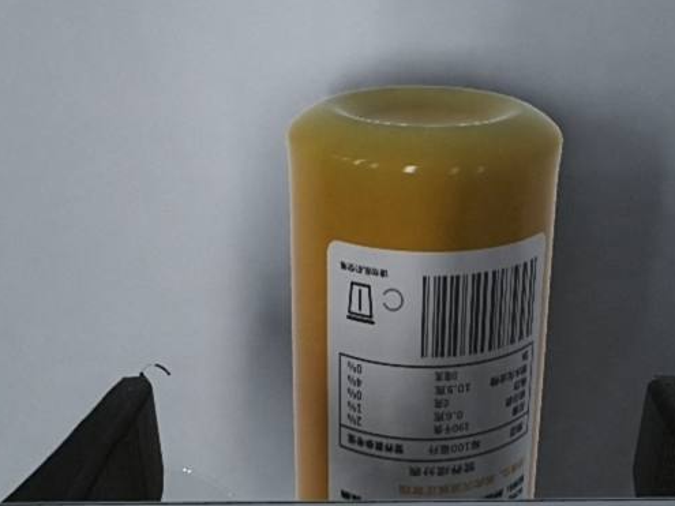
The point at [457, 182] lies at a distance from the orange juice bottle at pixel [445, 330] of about 28 millimetres.
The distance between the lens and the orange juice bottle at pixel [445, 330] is 163 millimetres.
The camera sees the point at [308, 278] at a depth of 173 millimetres.
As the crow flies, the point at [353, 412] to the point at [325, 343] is 14 millimetres.
